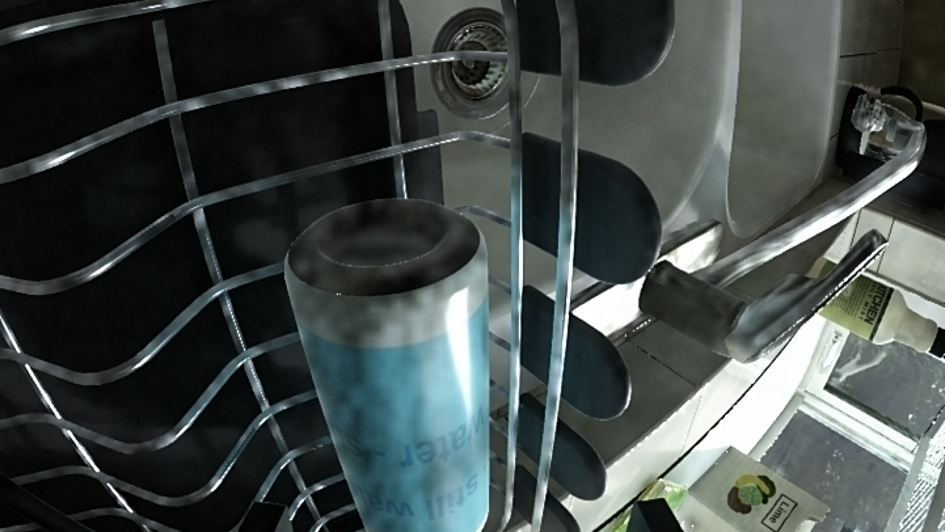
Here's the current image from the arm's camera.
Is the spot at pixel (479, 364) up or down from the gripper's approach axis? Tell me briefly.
Shift up.
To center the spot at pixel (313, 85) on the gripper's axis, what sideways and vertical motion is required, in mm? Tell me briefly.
Adjust 51 mm to the left and 106 mm up.
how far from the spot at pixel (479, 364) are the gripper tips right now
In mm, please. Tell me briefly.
approx 56 mm
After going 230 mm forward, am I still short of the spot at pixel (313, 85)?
no
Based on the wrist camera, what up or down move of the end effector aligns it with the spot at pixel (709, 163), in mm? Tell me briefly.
Estimate: 72 mm up.
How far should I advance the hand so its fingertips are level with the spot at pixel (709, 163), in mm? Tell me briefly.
About 314 mm.
